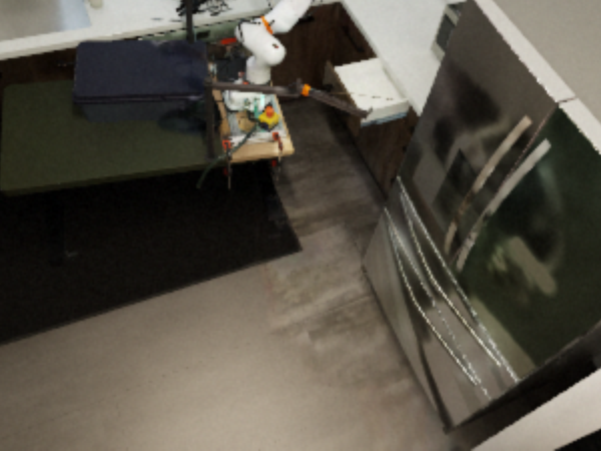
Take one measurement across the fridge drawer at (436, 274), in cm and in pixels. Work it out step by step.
Physical size ~ 89.4 cm
Opposite edges: (388, 198), (509, 388)
Size in the image = sqrt((509 - 388)**2 + (388 - 198)**2) = 225 px
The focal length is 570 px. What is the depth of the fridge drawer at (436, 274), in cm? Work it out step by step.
Depth = focal length * physical size / size in the image = 570 * 89.4 / 225 = 226.5 cm
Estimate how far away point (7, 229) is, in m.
2.93
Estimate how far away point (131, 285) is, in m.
2.84
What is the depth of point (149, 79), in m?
2.51
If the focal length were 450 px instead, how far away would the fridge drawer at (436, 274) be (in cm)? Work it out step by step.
Depth = focal length * physical size / size in the image = 450 * 89.4 / 225 = 178.8 cm
